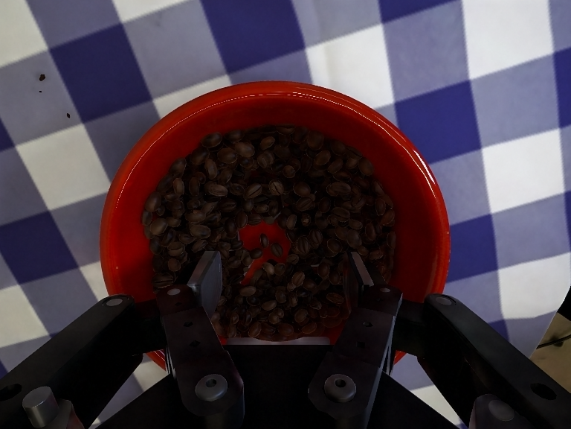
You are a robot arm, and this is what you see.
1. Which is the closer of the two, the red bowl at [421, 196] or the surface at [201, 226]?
the red bowl at [421, 196]
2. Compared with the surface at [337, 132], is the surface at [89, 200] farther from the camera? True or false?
true
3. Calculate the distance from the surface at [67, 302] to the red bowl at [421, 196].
roughly 0.231 meters
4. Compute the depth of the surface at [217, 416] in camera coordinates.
roughly 0.062 meters
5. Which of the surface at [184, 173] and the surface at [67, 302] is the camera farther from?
the surface at [67, 302]
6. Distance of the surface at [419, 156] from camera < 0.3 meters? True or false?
true
